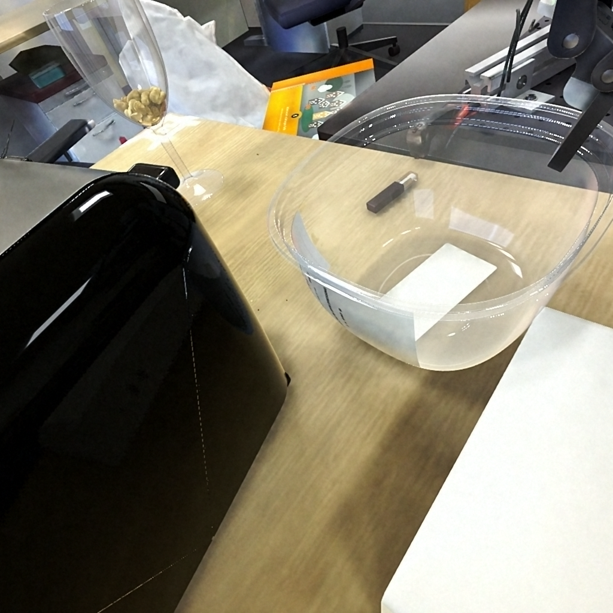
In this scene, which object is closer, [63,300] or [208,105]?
[63,300]

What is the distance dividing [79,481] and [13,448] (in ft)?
0.099

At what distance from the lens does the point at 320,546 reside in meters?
0.222

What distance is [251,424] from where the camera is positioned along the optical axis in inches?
9.30

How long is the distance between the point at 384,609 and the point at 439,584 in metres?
0.026

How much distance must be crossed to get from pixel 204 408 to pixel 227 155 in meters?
0.432

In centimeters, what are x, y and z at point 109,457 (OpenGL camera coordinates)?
(-7.4, -5.7, -15.0)

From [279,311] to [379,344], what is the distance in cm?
11.7

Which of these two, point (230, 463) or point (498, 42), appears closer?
point (230, 463)

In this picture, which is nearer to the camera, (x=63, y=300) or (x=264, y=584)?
(x=63, y=300)

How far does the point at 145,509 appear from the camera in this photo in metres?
0.173

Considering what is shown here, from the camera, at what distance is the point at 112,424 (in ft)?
0.484

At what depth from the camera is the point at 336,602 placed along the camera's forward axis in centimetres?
20.4

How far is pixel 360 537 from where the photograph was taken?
0.721ft

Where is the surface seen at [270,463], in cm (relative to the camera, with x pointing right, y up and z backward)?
(-2.4, -10.2, -25.8)

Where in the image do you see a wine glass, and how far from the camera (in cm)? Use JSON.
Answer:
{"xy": [133, 63], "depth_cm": 35.9}

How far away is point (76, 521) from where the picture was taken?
5.63 inches

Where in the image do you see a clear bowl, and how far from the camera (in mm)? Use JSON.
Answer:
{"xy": [436, 278], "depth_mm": 316}

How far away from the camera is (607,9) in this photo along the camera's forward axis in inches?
5.73
